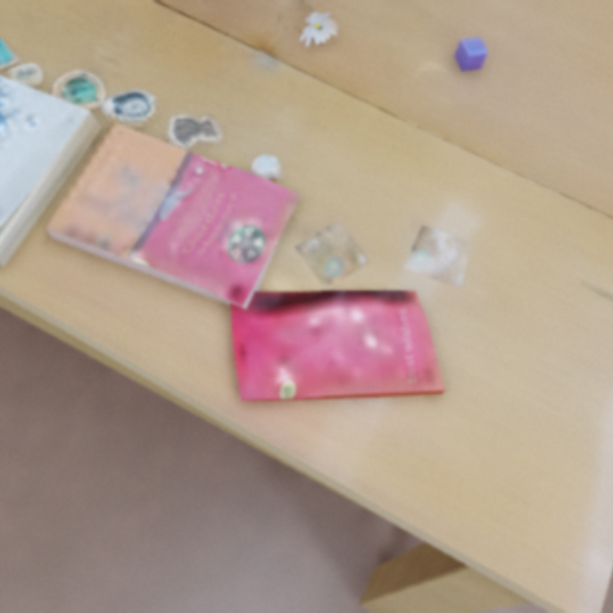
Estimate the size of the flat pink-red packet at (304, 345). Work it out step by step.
Actual size ≈ 20.7 cm
Endpoints: (233, 345), (434, 345)
Size in pixels = 434 - 233 = 201 px
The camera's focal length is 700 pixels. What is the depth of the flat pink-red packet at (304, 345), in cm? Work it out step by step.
Depth = focal length × actual size / size in pixels = 700 × 20.7 / 201 = 72.1 cm
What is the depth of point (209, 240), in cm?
74.6
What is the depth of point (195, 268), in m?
0.729
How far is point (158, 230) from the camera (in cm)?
74.5
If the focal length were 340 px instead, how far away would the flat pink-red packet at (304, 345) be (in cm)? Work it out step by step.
Depth = focal length × actual size / size in pixels = 340 × 20.7 / 201 = 35.0 cm
